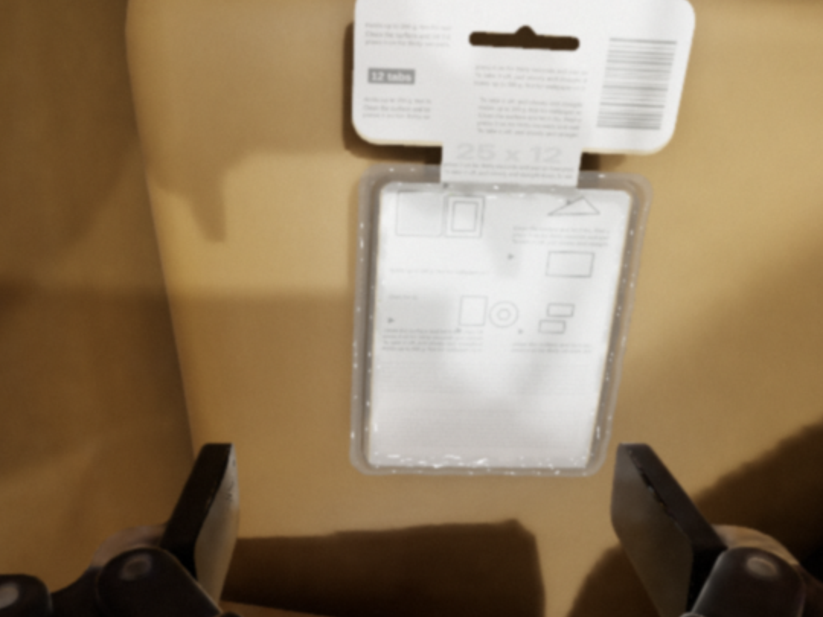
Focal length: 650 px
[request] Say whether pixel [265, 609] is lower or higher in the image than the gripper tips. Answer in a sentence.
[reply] Pixel [265, 609] is lower in the image.
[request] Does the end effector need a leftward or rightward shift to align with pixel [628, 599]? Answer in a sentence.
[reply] Measured against the claw, pixel [628, 599] lies right.
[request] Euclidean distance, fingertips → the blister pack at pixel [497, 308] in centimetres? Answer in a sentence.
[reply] Measured from the fingertips, the blister pack is 7.2 centimetres away.
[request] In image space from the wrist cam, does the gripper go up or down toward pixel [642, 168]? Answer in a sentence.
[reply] Seen from the hand camera, aiming at pixel [642, 168] calls for a shift up.
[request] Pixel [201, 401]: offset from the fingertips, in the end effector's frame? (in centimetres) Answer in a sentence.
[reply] The TCP reaches pixel [201, 401] after a tool-frame translation of 7.9 centimetres left, 3.1 centimetres down and 8.8 centimetres forward.
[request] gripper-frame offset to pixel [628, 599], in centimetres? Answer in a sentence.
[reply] Measured from the fingertips in the tool frame, pixel [628, 599] lies 10.2 centimetres right, 13.1 centimetres down and 9.5 centimetres forward.
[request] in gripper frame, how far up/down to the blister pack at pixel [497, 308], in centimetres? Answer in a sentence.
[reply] In the tool frame, the vertical correction needed to align with the blister pack at pixel [497, 308] is 1.6 centimetres up.
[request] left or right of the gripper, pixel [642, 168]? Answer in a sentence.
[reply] Relative to the end effector, pixel [642, 168] falls on the right.
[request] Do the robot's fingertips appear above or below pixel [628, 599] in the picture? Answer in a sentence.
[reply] The robot's fingertips appear above pixel [628, 599] in the picture.
